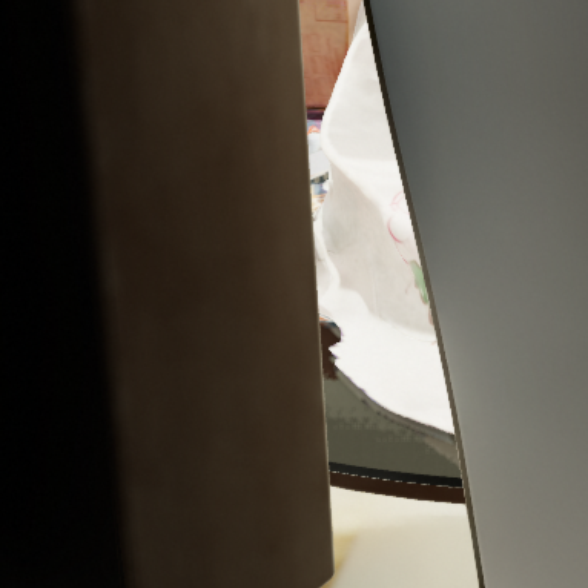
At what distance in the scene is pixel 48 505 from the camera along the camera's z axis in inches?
56.95

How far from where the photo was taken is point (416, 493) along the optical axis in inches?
74.64

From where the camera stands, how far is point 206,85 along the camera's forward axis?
1.394 meters

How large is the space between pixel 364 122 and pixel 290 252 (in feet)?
2.289

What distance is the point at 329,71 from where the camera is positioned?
2507 millimetres

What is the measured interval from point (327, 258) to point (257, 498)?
2.231 feet

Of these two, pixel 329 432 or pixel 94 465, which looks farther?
pixel 329 432

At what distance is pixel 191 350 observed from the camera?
4.696ft

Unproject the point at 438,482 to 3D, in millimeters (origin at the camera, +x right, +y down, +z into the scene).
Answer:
(106, 139, 1861)

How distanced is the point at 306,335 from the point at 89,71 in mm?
284

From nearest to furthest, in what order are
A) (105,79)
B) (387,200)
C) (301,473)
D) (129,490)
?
(105,79)
(129,490)
(301,473)
(387,200)

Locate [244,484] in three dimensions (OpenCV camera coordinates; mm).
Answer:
(-29, 113, 1504)

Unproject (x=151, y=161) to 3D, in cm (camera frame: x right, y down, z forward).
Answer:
(-7.7, -7.2, 136.6)

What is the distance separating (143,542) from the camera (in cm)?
143.0

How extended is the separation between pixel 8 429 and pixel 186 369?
0.355ft

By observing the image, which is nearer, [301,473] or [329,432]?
[301,473]

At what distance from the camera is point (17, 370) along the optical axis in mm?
1418

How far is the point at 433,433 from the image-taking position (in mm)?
1918

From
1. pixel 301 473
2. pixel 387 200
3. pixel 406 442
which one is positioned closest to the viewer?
pixel 301 473

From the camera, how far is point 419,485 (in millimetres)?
1892

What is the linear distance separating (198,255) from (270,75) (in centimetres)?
11.3

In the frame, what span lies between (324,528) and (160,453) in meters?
0.196

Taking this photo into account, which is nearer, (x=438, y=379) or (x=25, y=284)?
(x=25, y=284)
